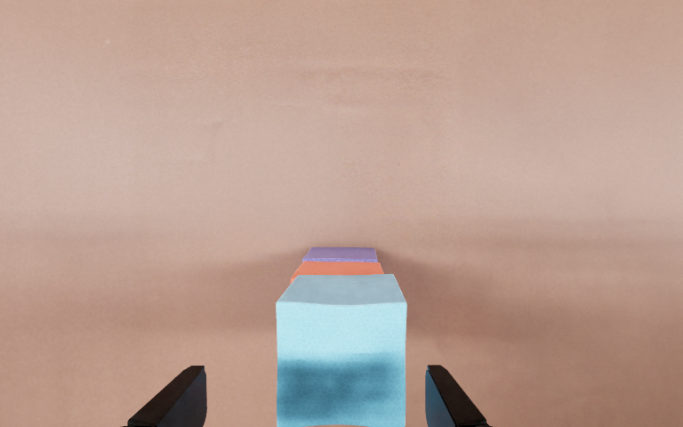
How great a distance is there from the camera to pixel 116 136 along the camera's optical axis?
0.345 metres

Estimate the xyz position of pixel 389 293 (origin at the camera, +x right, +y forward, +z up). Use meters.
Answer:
(0.024, 0.177, -0.040)

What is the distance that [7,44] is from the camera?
34.4 centimetres

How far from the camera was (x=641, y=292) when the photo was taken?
333 millimetres

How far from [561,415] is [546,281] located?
131 millimetres

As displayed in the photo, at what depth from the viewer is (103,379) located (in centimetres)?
35.7

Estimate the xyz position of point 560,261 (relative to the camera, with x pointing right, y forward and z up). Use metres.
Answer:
(0.206, 0.334, -0.045)

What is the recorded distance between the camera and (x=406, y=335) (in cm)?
34.3

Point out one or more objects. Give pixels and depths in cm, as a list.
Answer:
- purple block (322, 253): 30.4 cm
- blue block (354, 370): 16.3 cm

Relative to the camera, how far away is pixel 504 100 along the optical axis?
1.081ft

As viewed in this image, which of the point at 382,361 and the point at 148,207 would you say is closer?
the point at 382,361

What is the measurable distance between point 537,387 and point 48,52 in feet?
1.865

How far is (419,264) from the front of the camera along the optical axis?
0.339 metres

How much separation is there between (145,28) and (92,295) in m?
0.264

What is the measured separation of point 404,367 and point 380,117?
0.235 meters

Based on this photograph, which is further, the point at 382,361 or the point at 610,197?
the point at 610,197

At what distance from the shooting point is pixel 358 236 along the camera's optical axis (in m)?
0.340
